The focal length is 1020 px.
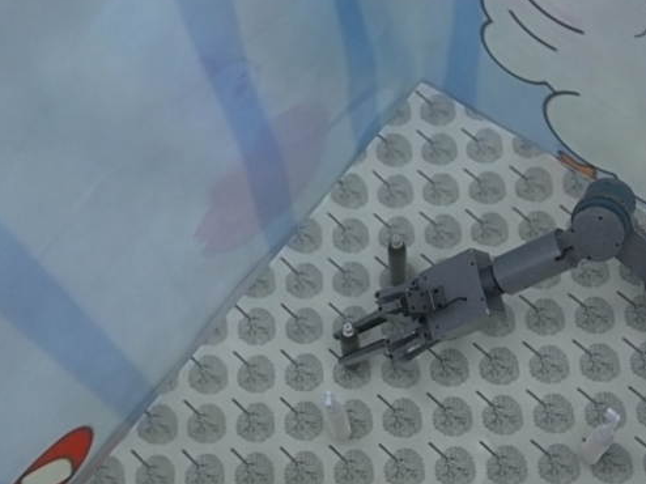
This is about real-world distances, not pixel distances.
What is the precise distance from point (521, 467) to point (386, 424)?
17.6 centimetres

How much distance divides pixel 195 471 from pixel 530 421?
0.427 meters

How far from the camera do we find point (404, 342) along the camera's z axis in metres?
1.242

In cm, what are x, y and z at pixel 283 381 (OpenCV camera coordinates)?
(-5.1, 18.0, 134.9)

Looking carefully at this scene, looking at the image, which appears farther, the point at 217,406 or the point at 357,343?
the point at 217,406

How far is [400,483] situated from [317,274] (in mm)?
297

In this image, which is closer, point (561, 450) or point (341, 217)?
point (561, 450)

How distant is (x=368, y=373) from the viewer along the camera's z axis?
1.343 meters

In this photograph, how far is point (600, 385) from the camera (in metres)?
1.311

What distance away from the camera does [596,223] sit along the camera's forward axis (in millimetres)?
1068

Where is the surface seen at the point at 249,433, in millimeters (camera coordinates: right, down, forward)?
(-93, 243, 1328)

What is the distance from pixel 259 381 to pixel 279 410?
46mm

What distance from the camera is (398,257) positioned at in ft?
4.182

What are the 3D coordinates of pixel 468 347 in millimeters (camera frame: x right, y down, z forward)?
(192, 138, 1344)

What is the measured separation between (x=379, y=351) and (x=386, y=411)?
0.113 meters

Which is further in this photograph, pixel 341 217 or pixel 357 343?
pixel 341 217

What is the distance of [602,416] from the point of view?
129.6cm

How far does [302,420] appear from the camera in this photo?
4.356 feet

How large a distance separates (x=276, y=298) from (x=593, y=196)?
1.573ft

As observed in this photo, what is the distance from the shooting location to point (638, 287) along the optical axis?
1354mm

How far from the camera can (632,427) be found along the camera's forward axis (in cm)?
128.8
